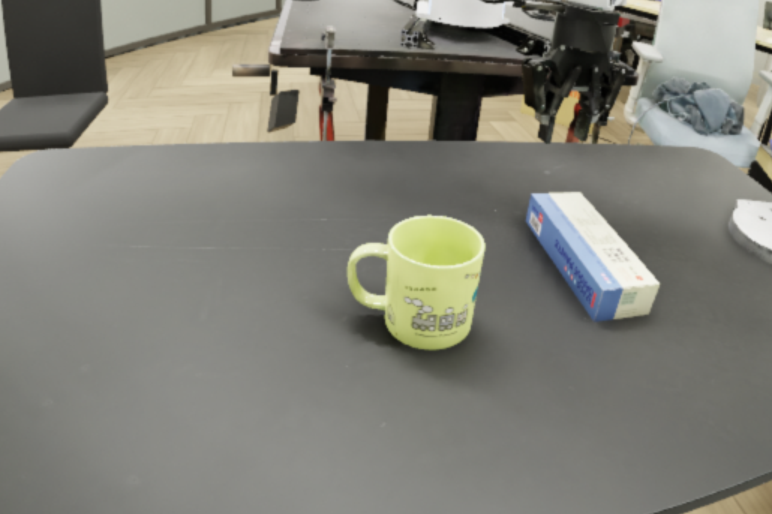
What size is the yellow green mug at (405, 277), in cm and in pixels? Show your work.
Physical size ≈ 11.8 cm
Opposite edges: (348, 267), (476, 290)
Apparent size = sqrt((476 - 348)^2 + (290 - 267)^2) = 130 px
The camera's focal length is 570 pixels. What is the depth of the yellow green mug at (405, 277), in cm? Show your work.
Distance from the camera = focal length * physical size / apparent size = 570 * 11.8 / 130 = 51.7 cm
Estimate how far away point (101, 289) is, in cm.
51.2
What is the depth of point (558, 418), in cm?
45.4
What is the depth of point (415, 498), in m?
0.37
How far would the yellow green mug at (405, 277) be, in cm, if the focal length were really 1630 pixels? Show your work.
Distance from the camera = focal length * physical size / apparent size = 1630 * 11.8 / 130 = 148.0 cm
